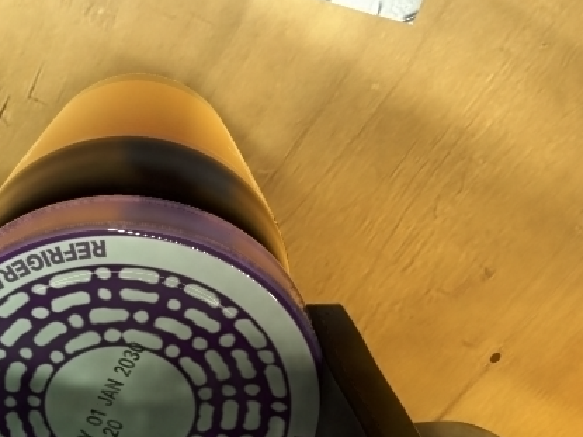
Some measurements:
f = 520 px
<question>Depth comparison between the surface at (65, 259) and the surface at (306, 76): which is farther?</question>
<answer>the surface at (306, 76)</answer>
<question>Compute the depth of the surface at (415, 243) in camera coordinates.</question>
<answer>~10.0in</answer>
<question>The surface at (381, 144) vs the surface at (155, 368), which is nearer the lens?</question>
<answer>the surface at (155, 368)</answer>
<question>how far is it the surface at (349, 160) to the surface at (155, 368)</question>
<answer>~6.4in</answer>
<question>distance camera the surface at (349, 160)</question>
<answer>~9.1in</answer>
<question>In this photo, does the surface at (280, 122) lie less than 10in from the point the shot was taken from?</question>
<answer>yep</answer>
